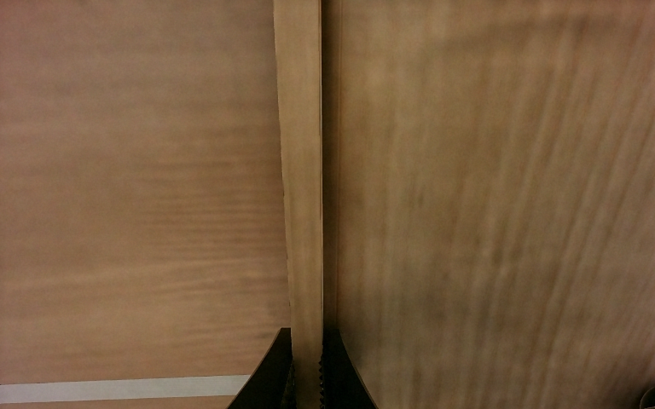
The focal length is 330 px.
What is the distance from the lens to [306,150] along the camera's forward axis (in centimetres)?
6.3

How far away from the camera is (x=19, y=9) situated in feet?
0.293

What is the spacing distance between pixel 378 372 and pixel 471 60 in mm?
93

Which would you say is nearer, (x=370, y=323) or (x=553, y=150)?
(x=553, y=150)

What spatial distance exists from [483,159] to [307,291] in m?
0.052

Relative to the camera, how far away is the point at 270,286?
0.121 metres

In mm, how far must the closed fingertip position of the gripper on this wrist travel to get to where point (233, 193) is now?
54

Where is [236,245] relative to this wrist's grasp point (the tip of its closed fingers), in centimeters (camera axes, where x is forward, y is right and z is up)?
(1.4, -2.6, 3.0)

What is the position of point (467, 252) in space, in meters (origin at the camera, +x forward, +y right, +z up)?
(0.088, 0.038, -0.013)

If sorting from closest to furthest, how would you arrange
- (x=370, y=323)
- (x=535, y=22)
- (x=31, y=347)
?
(x=535, y=22) → (x=370, y=323) → (x=31, y=347)

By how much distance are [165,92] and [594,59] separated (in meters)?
0.107

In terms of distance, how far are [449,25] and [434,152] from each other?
26mm

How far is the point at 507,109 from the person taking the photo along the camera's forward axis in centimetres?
7.4

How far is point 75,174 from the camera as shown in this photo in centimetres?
10.7

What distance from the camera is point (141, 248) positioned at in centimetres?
11.6

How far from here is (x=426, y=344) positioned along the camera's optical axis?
0.101 metres

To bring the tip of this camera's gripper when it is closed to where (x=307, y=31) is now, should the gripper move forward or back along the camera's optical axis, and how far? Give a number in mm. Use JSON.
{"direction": "back", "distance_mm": 45}

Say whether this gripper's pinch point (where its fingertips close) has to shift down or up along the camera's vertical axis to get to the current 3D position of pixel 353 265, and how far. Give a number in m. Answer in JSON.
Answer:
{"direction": "up", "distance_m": 0.027}

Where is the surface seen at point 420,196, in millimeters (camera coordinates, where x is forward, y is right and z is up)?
(82, 23, 2)

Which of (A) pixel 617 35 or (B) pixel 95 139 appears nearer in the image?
(A) pixel 617 35

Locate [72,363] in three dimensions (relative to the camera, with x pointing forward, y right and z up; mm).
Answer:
(138, -107, -67)

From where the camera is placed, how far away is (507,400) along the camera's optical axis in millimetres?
109

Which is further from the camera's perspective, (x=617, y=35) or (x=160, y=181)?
(x=160, y=181)

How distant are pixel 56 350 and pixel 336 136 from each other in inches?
5.86

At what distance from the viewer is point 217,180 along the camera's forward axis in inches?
4.17

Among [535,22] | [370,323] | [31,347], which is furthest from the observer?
[31,347]

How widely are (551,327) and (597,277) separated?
0.064 ft
